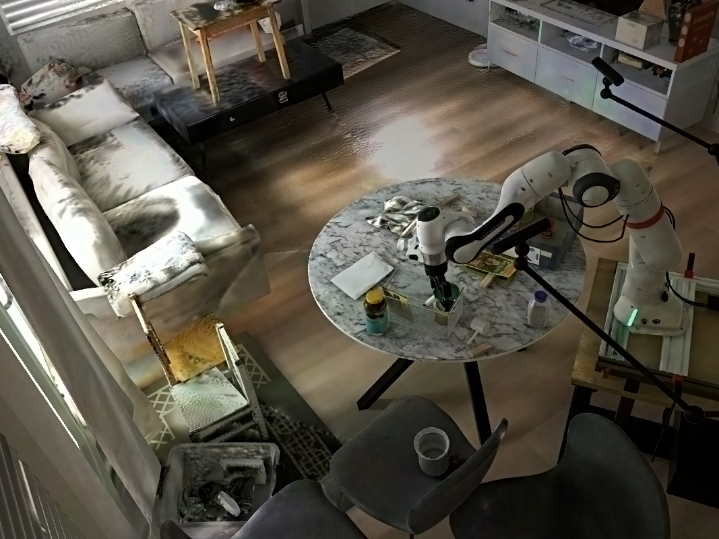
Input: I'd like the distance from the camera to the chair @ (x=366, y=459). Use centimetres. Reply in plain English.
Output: Maybe 225 cm.
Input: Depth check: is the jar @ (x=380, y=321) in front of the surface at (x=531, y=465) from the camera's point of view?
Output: Yes.
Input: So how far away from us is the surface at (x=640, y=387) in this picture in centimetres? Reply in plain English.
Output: About 207 cm.
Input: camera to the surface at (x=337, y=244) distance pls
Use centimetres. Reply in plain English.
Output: About 266 cm.
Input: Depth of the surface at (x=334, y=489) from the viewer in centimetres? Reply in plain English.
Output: Somewhere near 267 cm.
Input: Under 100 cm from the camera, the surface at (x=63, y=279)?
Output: No.
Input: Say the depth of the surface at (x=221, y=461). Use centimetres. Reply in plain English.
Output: I'd estimate 261 cm.
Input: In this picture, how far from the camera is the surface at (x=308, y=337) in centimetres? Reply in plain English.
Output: That's 331 cm.
